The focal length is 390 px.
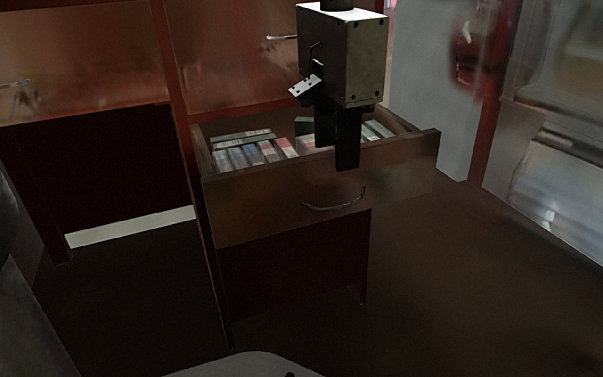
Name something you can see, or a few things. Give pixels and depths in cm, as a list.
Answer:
- green packet (241,135): 59.7 cm

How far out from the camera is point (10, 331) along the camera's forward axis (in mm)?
100

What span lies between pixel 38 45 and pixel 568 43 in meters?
1.15

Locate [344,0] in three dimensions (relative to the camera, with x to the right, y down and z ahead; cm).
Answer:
(4.3, -19.0, 39.4)

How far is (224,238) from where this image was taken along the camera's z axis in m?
0.48

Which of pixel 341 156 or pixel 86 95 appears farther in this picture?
pixel 86 95

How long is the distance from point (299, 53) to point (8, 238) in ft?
1.45

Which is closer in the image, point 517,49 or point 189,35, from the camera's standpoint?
point 189,35

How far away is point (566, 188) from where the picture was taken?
3.282 feet

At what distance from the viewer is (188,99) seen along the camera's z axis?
1.843ft

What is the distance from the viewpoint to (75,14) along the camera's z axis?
0.47 m

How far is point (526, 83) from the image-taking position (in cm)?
108.7

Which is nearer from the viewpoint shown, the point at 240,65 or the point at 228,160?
the point at 228,160

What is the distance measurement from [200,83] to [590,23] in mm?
954

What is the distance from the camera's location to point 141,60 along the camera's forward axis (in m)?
0.52

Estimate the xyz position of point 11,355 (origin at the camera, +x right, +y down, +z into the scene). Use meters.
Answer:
(-0.074, 0.042, 0.099)

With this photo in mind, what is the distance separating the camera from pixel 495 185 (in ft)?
4.06

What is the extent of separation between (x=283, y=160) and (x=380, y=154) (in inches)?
5.11
